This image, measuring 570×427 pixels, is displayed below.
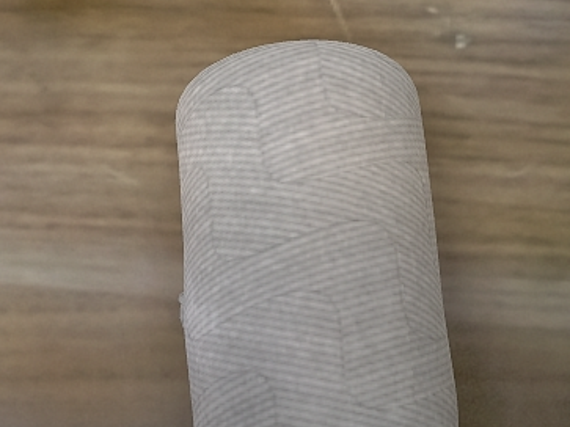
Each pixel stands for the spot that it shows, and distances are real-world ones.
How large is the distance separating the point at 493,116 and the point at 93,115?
0.09m

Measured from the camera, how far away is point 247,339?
0.17 metres

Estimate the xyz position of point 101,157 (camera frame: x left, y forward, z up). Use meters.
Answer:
(0.042, 0.223, 0.013)

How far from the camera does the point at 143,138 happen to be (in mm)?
225

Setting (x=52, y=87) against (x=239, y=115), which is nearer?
(x=239, y=115)

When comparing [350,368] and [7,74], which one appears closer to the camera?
[350,368]

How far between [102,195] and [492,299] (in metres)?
0.09

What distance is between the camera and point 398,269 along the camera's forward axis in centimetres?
17.2

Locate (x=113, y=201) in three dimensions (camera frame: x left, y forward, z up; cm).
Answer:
(3.9, 22.1, 0.3)

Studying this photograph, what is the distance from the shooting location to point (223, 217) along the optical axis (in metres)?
0.17

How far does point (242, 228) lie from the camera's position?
172mm

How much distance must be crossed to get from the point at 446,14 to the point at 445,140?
1.24 inches

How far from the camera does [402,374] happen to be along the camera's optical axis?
0.17 metres

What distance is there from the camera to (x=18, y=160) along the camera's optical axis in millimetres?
223

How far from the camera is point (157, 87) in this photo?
0.747 feet

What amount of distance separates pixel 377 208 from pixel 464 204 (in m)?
0.06

